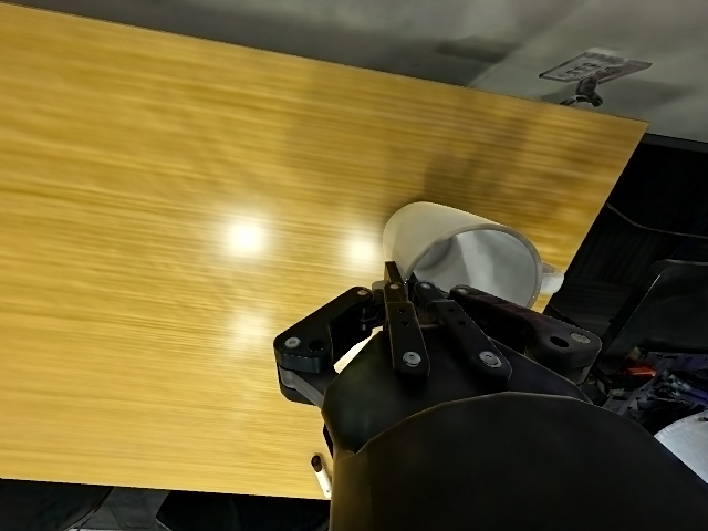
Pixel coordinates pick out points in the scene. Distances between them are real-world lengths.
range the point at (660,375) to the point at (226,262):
0.714 meters
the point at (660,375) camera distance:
0.396 meters
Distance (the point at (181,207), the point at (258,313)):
0.150 meters
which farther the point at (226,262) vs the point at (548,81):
the point at (548,81)
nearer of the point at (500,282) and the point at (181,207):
the point at (500,282)
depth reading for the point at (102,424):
0.399 meters
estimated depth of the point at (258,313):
0.306 meters
